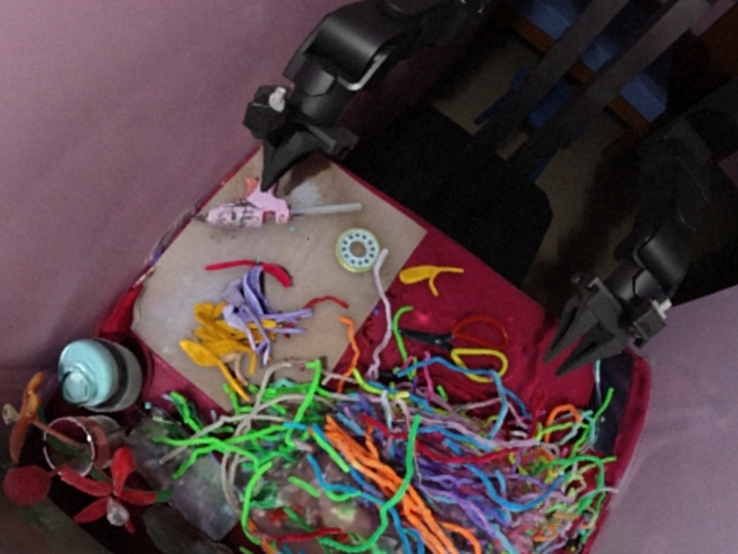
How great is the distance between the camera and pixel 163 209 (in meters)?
0.44

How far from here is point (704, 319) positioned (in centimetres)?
60.7

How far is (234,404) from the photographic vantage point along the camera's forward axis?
454mm

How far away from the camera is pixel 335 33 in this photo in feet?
1.09

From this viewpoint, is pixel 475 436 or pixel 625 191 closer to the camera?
pixel 475 436

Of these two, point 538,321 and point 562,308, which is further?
point 562,308

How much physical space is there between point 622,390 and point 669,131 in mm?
433

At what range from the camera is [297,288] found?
0.53m

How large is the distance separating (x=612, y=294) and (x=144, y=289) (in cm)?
54.1

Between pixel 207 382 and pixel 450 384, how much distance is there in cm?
31.0

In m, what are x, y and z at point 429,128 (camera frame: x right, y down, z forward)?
(0.189, -0.471, 1.272)

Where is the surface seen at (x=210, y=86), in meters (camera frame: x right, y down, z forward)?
(-0.158, -0.183, 0.363)

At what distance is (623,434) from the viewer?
572 millimetres

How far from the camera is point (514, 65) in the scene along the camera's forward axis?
6.071ft

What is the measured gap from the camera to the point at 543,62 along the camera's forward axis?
0.62 metres

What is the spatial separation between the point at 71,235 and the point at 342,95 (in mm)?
279

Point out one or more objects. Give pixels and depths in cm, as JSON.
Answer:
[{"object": "artificial flowers", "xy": [33, 486], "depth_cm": 22.9}, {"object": "pink glue gun", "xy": [254, 210], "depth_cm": 51.3}, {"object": "round container", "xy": [133, 390], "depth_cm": 41.1}]
